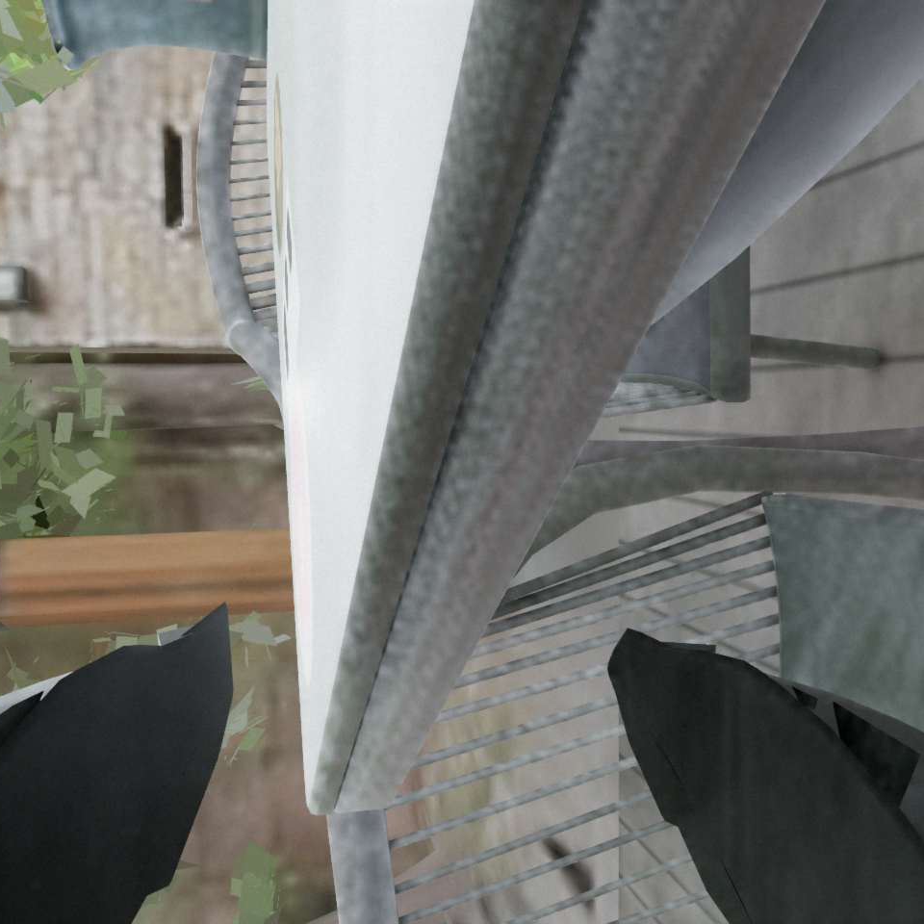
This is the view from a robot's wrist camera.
### How far forward of the tool tip is the point at (330, 274), along the tool axis?
8 millimeters

### What side-to-side motion aligns the claw with the point at (330, 274)?
left: 15 millimeters

### depth from camera for the point at (187, 4)
459 millimeters

### to reach the point at (187, 4) do the jaws go right? (Y/N)
N

### In camera terms, does the TCP go up or down to point at the point at (187, 4)?
up

### In the hand cam, gripper up or down to aim squarely at the point at (330, 274)?
up

